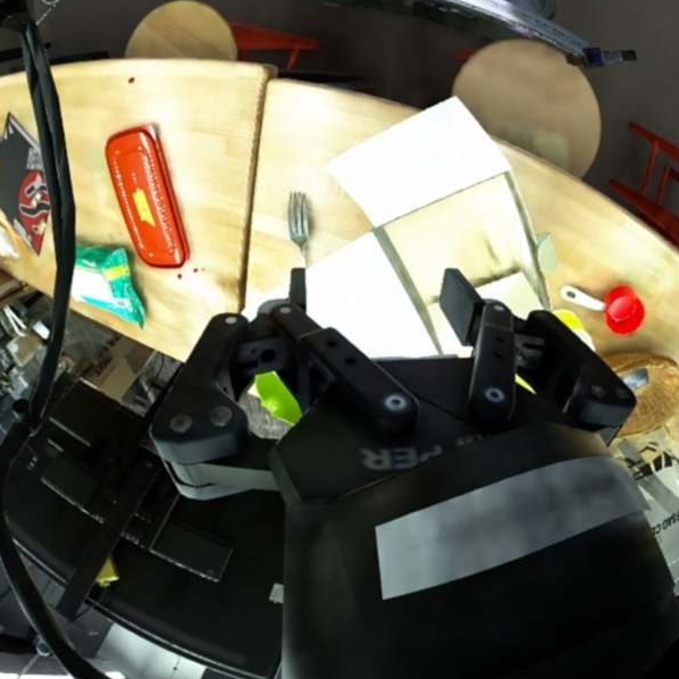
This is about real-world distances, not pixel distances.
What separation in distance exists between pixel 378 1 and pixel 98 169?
0.991 m

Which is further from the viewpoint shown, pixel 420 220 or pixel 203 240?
pixel 203 240

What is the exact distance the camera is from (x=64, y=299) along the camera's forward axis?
0.073 meters

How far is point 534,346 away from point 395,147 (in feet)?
0.422

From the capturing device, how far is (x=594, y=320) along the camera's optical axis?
0.411 meters

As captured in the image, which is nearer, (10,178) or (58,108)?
(58,108)

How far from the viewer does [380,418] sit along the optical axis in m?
0.074

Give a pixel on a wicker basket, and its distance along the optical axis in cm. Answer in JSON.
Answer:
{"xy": [629, 365], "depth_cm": 36.8}

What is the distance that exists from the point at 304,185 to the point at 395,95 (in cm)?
96.3

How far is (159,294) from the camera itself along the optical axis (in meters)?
0.574

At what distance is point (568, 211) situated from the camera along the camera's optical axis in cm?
32.9

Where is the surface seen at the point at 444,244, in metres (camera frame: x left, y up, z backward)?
(-0.082, 0.071, -0.250)

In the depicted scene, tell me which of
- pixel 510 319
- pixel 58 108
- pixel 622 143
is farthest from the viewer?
pixel 622 143

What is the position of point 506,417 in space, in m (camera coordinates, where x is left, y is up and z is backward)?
(-0.041, -0.019, -0.076)

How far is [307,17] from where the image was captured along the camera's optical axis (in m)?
0.846

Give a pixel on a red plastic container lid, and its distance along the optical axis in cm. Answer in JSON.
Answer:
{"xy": [142, 183], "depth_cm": 40.6}

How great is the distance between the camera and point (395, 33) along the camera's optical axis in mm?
848

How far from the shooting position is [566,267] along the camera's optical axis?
1.230ft

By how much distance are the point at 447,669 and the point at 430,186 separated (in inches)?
9.29
